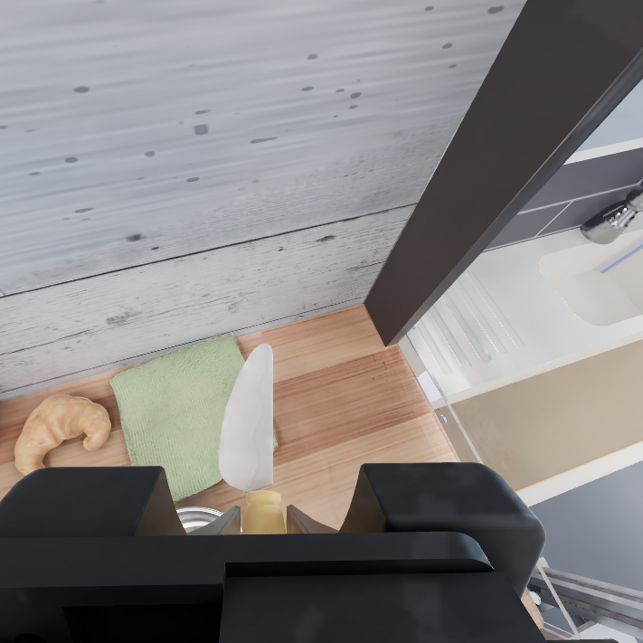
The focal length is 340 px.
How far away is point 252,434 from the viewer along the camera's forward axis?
156 millimetres

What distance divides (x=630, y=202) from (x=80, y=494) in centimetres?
43.9

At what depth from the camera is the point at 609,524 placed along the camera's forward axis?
80.0 centimetres

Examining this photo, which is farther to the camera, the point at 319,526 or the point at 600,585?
the point at 600,585

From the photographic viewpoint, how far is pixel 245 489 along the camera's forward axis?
14.2cm

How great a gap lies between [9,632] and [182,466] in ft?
0.71

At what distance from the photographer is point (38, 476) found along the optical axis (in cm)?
3.9

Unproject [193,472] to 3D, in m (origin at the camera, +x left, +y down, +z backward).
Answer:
(0.095, 0.109, -0.220)

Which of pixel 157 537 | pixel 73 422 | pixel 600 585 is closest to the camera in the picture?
pixel 157 537

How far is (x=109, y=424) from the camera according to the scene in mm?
224

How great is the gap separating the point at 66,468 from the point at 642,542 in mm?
1095

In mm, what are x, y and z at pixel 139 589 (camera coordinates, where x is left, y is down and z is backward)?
(18, 26, -29)

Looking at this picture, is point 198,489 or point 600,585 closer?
point 198,489

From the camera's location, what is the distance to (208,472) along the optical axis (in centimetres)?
22.2

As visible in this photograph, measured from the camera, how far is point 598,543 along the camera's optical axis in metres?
0.78

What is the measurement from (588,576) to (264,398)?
2.982 feet

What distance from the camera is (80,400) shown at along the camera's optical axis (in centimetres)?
21.6
